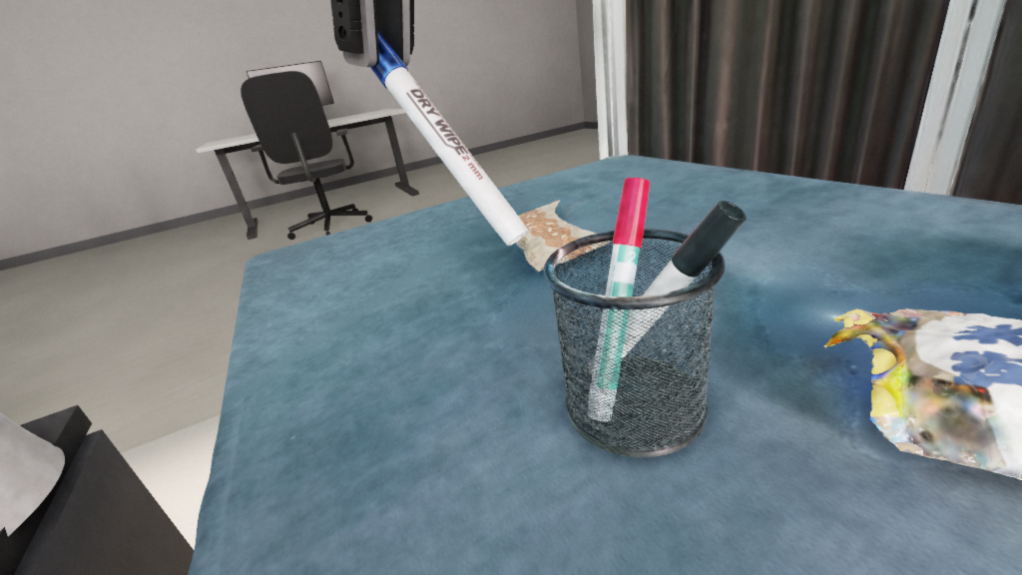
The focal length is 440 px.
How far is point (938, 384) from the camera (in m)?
0.20
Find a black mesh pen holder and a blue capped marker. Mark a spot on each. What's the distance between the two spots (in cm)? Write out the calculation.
Black mesh pen holder: at (622, 438), depth ~ 24.4 cm
Blue capped marker: at (500, 213), depth ~ 22.9 cm
Difference in the image plane ~ 14.0 cm
Depth difference = 24.4 - 22.9 = 1.5 cm
Distance = sqrt(difference in the image plane**2 + depth difference**2) = sqrt(14.0**2 + 1.5**2) = 14.1 cm
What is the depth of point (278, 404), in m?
0.33
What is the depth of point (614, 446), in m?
0.24
